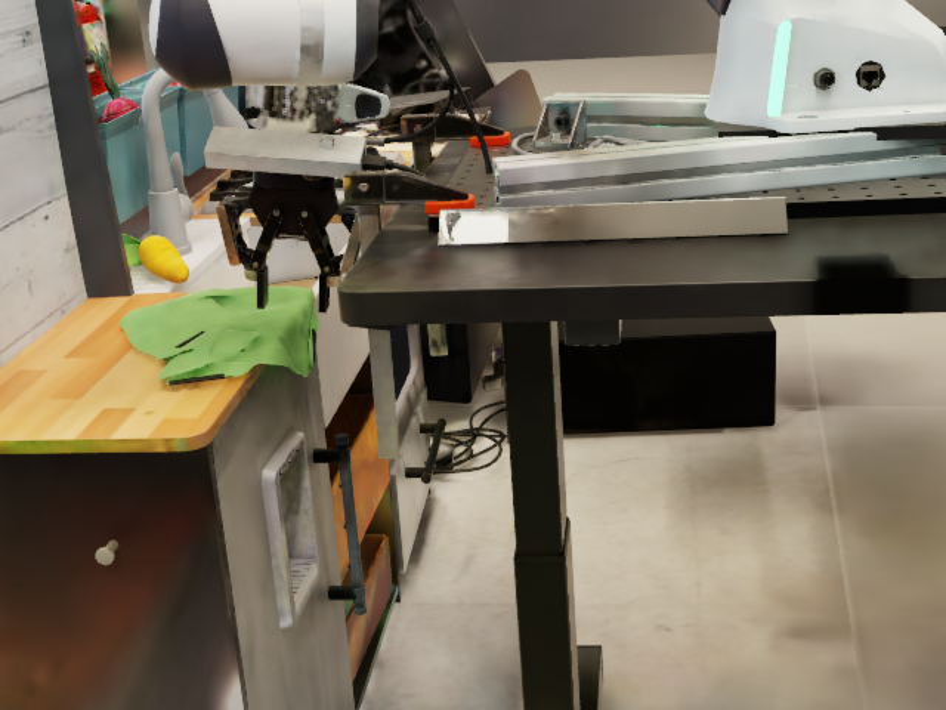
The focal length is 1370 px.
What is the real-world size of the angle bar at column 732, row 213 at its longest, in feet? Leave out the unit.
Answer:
0.9
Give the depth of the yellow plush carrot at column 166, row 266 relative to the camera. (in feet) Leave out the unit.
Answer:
4.9
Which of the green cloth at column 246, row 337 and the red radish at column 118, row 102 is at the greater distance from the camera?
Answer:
red radish
